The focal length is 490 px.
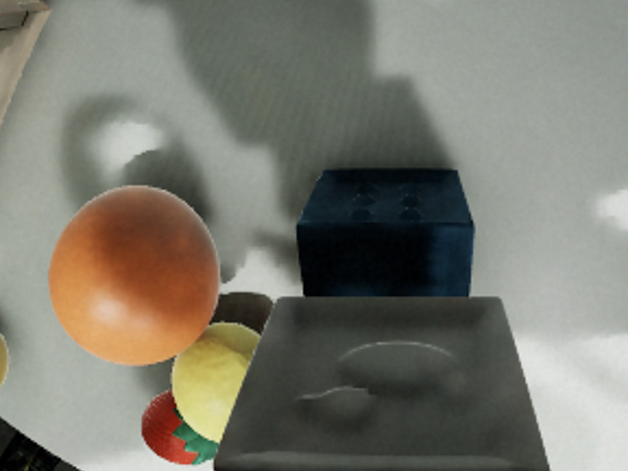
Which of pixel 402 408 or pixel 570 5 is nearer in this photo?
pixel 402 408

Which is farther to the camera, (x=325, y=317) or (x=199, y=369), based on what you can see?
(x=199, y=369)

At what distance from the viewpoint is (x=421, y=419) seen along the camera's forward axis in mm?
80

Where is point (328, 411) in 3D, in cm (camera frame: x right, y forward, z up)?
(0.2, 8.3, -3.1)

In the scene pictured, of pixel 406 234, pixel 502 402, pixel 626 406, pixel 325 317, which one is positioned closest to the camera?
pixel 502 402

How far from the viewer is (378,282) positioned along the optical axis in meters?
0.158

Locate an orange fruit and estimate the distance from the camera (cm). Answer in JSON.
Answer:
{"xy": [149, 264], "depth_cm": 16.2}

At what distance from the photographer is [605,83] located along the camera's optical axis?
0.162m

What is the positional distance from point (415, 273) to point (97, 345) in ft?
0.384

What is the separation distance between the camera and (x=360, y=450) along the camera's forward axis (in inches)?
2.98

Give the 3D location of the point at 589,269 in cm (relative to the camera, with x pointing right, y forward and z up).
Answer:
(12.4, 19.6, -1.4)

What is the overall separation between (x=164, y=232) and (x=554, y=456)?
254 mm

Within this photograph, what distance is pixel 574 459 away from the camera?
0.822ft

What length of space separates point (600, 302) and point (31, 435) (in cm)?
40.6

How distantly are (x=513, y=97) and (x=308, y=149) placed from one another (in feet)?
0.273

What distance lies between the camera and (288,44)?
7.06 inches

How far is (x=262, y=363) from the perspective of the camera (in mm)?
95

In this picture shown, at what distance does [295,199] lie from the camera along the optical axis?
20.7cm

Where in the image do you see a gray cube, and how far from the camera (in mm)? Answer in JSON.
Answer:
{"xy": [315, 443], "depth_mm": 78}
